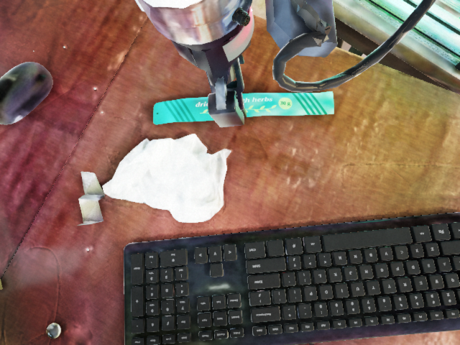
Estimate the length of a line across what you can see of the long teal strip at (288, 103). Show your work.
Actual size ≈ 3.2 cm
Edges: (288, 93), (288, 115)
Size in pixels = 115 - 93 = 22 px
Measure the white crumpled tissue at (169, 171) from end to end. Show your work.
Actual size ≈ 14.4 cm
Edges: (125, 156), (222, 190)
Size in pixels = √((222 - 125)² + (190 - 156)²) = 103 px
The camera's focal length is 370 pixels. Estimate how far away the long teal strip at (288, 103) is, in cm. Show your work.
Distance = focal length · actual size / size in pixels = 370 · 3.2 / 22 = 53.8 cm
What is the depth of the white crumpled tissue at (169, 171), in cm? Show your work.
Distance = focal length · actual size / size in pixels = 370 · 14.4 / 103 = 51.7 cm
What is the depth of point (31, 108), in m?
0.540
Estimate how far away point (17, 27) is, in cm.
57.9
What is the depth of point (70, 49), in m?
0.566
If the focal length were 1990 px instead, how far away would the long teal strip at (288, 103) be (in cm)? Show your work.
Distance = focal length · actual size / size in pixels = 1990 · 3.2 / 22 = 289.5 cm
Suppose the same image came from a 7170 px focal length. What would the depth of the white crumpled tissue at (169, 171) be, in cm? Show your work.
Distance = focal length · actual size / size in pixels = 7170 · 14.4 / 103 = 1002.4 cm
